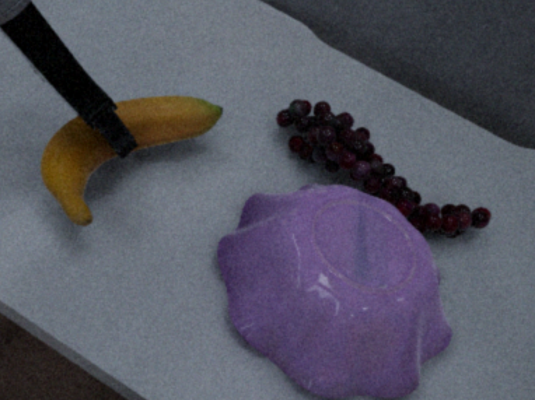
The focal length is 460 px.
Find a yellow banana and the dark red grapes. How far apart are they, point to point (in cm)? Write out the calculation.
Yellow banana: at (77, 160), depth ≈ 36.3 cm
Dark red grapes: at (335, 153), depth ≈ 45.0 cm
Difference in the image plane ≈ 22.2 cm
Depth difference = 45.0 − 36.3 = 8.7 cm
Total distance = √(difference in the image plane² + depth difference²) = √(22.2² + 8.7²) = 23.8 cm
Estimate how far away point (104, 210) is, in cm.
40.1
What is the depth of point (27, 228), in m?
0.37
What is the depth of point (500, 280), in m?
0.48
